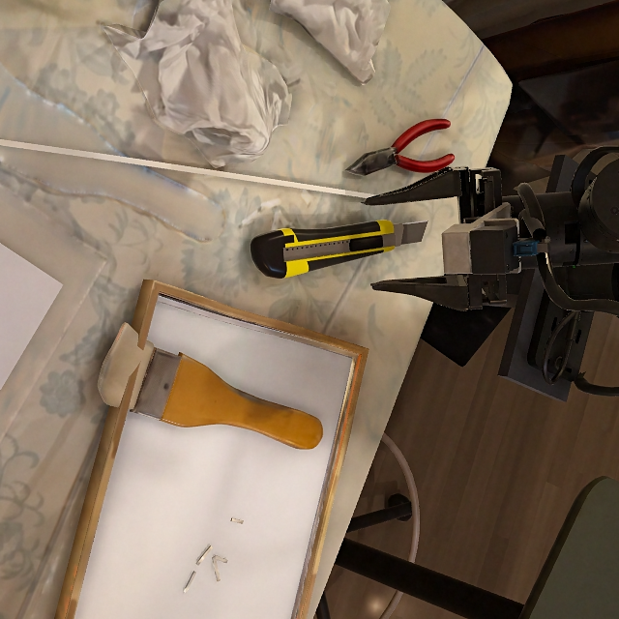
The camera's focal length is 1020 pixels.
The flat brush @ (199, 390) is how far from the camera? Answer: 74.0cm
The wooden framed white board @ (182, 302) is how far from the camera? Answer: 73.3cm
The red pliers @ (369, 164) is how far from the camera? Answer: 83.7cm
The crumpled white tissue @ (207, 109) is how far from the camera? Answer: 71.6cm
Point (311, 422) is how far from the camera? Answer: 80.6cm
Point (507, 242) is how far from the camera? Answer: 67.9cm
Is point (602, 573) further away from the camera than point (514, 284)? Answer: Yes
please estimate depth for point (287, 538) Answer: 80.7cm
